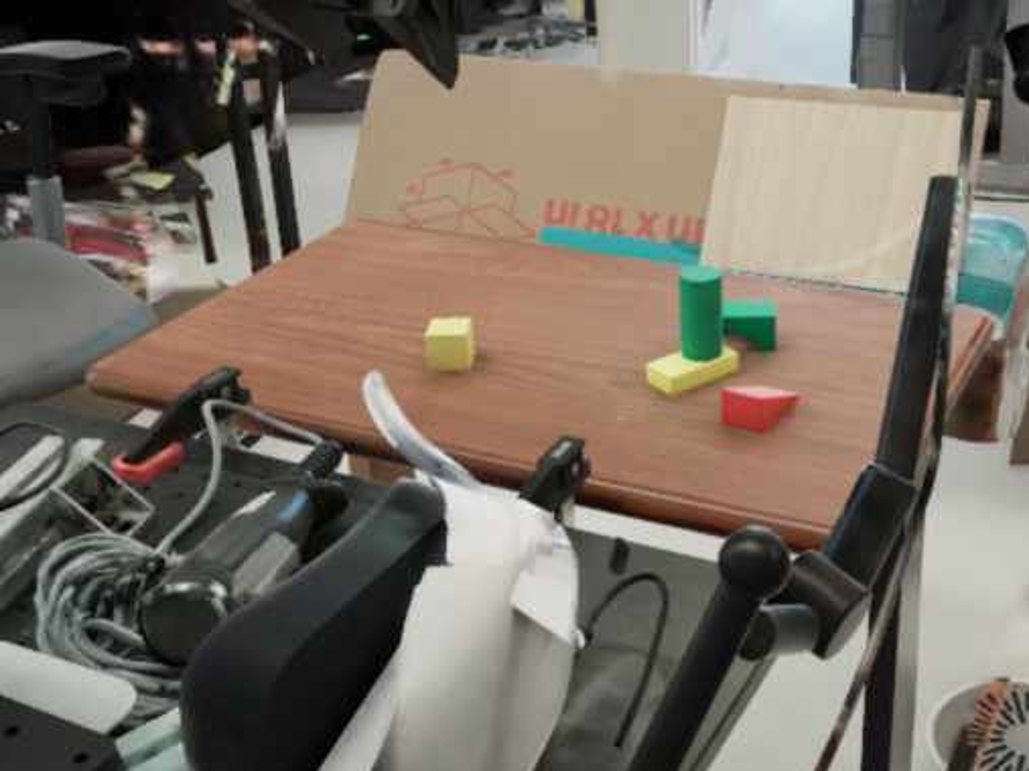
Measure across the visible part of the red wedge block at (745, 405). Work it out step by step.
True size ~ 4.4 cm
Endpoints: (720, 401), (783, 413)
Size in the image = sqrt((783 - 720)**2 + (413 - 401)**2) = 64 px
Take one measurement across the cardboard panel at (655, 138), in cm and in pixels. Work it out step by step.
True size ~ 15.1 cm
Endpoints: (647, 239), (661, 71)
Size in the image = sqrt((661 - 647)**2 + (239 - 71)**2) = 169 px
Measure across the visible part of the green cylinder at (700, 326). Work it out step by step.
True size ~ 6.6 cm
Endpoints: (700, 266), (700, 361)
Size in the image = 361 - 266 = 95 px
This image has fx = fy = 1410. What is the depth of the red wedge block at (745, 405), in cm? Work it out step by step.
Depth = focal length * true size / size in the image = 1410 * 4.4 / 64 = 96.9 cm
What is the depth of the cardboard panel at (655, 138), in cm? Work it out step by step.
Depth = focal length * true size / size in the image = 1410 * 15.1 / 169 = 126.0 cm
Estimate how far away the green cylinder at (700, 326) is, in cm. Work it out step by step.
Depth = focal length * true size / size in the image = 1410 * 6.6 / 95 = 98.0 cm
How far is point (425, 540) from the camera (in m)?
0.569
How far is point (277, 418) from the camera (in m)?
0.970
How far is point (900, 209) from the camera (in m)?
1.157
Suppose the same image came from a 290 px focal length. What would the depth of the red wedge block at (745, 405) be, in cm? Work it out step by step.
Depth = focal length * true size / size in the image = 290 * 4.4 / 64 = 19.9 cm
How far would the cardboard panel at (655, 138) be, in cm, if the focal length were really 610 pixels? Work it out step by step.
Depth = focal length * true size / size in the image = 610 * 15.1 / 169 = 54.5 cm
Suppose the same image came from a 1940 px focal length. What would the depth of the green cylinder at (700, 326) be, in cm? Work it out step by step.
Depth = focal length * true size / size in the image = 1940 * 6.6 / 95 = 134.8 cm
